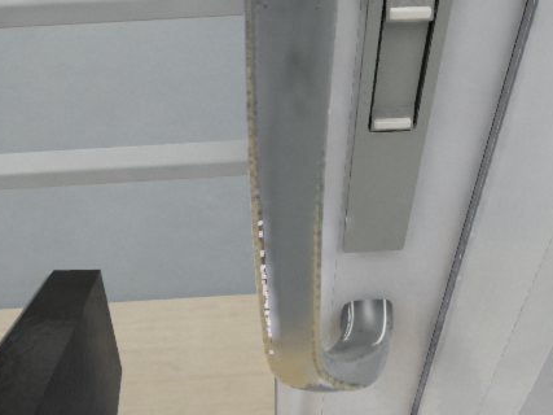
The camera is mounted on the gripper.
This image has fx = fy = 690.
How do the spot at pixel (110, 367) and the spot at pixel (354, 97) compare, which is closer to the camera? The spot at pixel (110, 367)
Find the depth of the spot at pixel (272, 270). 8.3 inches
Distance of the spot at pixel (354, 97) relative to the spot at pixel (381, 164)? 1.3 inches
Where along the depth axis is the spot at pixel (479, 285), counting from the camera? 12.5 inches
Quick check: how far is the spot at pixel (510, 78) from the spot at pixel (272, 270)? 4.2 inches
